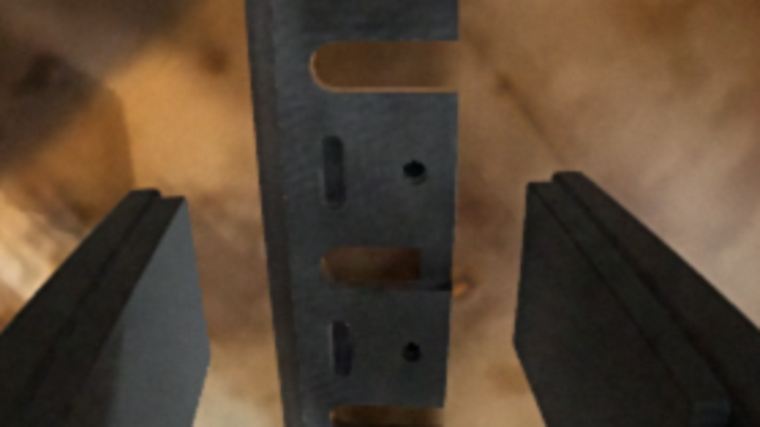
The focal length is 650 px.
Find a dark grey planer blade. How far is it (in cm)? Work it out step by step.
Pixel: (352, 142)
Opposite edges: (262, 216), (454, 216)
Apparent size = 454 - 262 = 192 px
Actual size: about 2.6 cm
Depth = focal length * actual size / apparent size = 650 * 2.6 / 192 = 8.8 cm
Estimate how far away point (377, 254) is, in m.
0.094
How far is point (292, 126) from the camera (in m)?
0.081
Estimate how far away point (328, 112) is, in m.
0.080
